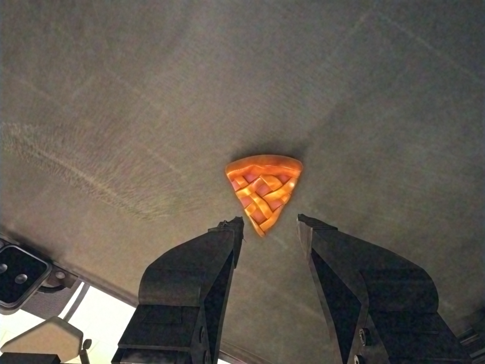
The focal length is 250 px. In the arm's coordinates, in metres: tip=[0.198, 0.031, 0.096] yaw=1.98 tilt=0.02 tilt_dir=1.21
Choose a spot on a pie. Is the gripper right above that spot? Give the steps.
Pie: at (260, 174)
Where the gripper would land: (267, 188)
Error right in the image ≈ -0.004 m
Error up in the image ≈ 0.013 m
Image right, in the arm's axes = (cos(yaw), sin(yaw)) = (cos(1.98), sin(1.98)) = (-0.398, 0.917)
Image up, in the arm's axes = (-sin(yaw), cos(yaw)) = (-0.917, -0.398)
Move = error right × image right + error up × image up = -0.004 × (-0.398, 0.917) + 0.013 × (-0.917, -0.398) = (-0.010, -0.009) m
New position = tip + move = (0.198, 0.031) + (-0.010, -0.009) = (0.188, 0.022) m
Length of the move = √((-0.010)² + (-0.009)²) = 0.013 m
Lined up (within 0.02 m)? 0.013 < 0.02, so yes
